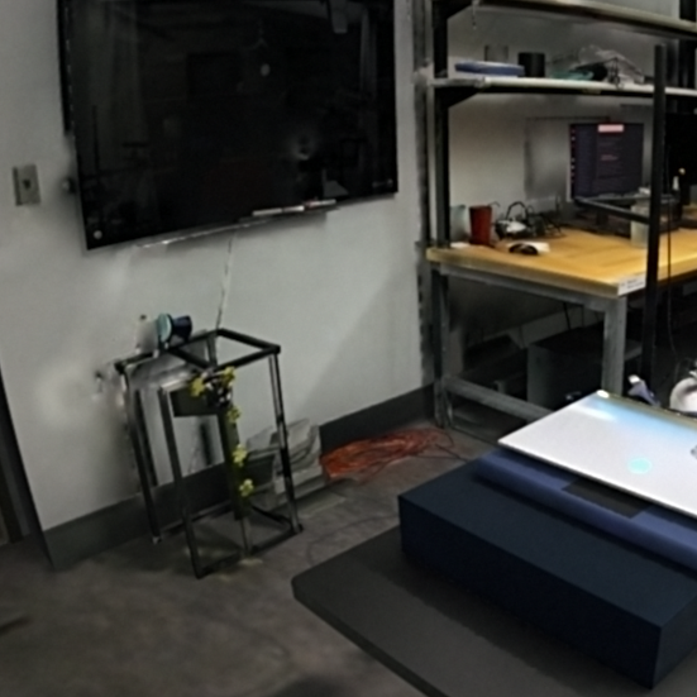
<question>For this photo, is point 536,572 or point 510,91 closer to the camera?</question>
<answer>Point 536,572</answer>
<question>Work out how far the dark blue box near 450,521 is from the camera's viewpoint. In feet, please.</question>
<answer>3.1 feet</answer>
<question>Point 201,123 or point 348,631, farther from camera?</question>
<answer>Point 201,123</answer>
<question>Say how far the dark blue box near 450,521 is from point 99,323. In feet, please.</question>
<answer>5.6 feet</answer>
<question>Which of these is closer to the viewer: point 378,67 or point 99,323?</question>
<answer>Point 99,323</answer>
<question>what depth is point 151,548 at
In feet, please.</question>
<answer>8.3 feet</answer>
